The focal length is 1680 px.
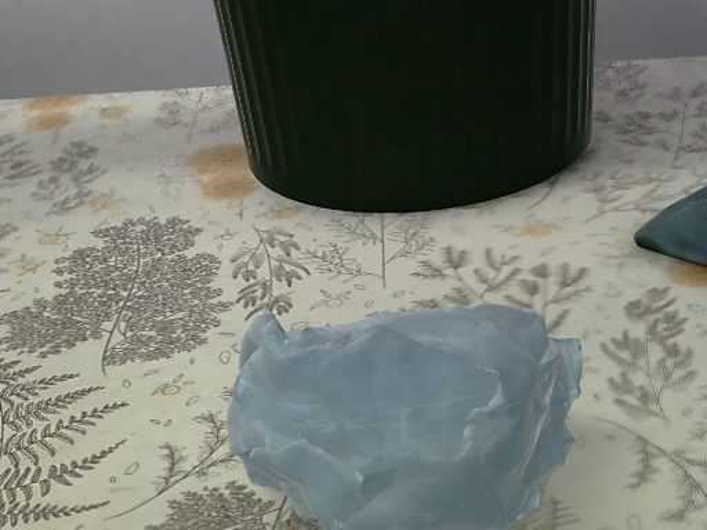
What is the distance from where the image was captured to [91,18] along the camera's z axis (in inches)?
42.43

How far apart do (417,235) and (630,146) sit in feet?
0.469

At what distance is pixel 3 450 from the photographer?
26.28 inches

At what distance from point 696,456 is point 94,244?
0.347 m

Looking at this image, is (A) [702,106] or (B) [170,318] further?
(A) [702,106]

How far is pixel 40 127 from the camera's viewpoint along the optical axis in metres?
0.998

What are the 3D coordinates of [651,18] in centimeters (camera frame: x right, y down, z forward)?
(18.5, -15.3, 104.7)

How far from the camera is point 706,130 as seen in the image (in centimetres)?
89.2

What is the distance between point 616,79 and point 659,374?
341mm

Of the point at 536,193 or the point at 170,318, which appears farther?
the point at 536,193

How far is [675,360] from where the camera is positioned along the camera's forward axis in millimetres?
678

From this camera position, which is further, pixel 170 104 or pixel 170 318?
pixel 170 104

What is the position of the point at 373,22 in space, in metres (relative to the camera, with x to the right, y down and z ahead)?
(0.009, -0.112, 0.782)

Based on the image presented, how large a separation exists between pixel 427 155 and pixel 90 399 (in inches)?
8.51

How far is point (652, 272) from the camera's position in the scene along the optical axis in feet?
2.460

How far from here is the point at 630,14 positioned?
1.047 metres

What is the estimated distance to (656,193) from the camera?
82.5cm
